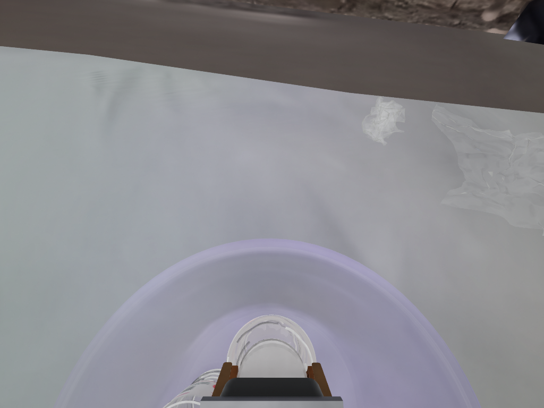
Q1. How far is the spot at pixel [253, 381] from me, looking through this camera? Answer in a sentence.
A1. The camera sees the spot at pixel [253, 381] at a depth of 6.3 centimeters.

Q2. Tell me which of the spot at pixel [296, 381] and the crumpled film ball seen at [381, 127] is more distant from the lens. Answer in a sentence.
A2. As for the spot at pixel [296, 381] and the crumpled film ball seen at [381, 127], the farther away is the crumpled film ball seen at [381, 127].

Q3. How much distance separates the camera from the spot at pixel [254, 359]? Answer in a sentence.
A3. The spot at pixel [254, 359] sits 12.4 centimeters from the camera.

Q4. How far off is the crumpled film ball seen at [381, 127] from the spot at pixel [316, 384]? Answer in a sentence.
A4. The distance separating the spot at pixel [316, 384] and the crumpled film ball seen at [381, 127] is roughly 40.3 centimeters.

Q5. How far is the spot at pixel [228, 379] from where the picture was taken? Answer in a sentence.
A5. The depth of the spot at pixel [228, 379] is 11.9 centimeters.

